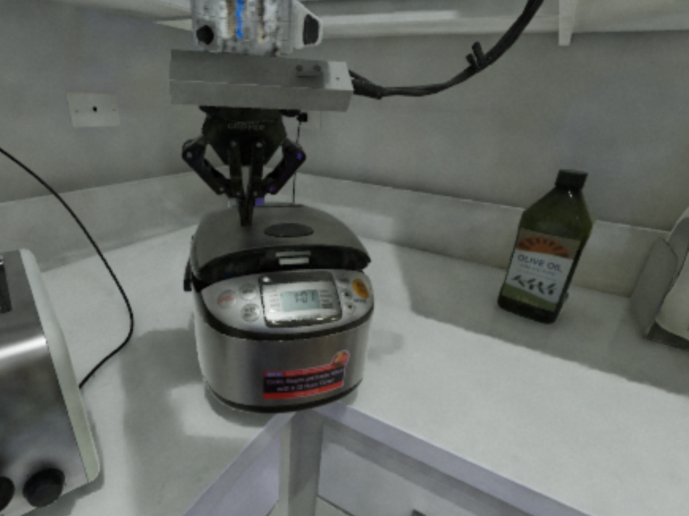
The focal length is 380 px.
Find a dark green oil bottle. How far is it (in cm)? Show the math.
Location: (561, 228)
Edge pixels: (525, 317), (568, 189)
Apparent size = √((568 - 525)² + (317 - 189)²) = 135 px
Actual size ≈ 24.6 cm
Depth = focal length × actual size / apparent size = 380 × 24.6 / 135 = 69.2 cm
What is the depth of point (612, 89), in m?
0.75
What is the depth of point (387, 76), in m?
0.96
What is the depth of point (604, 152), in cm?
79.1
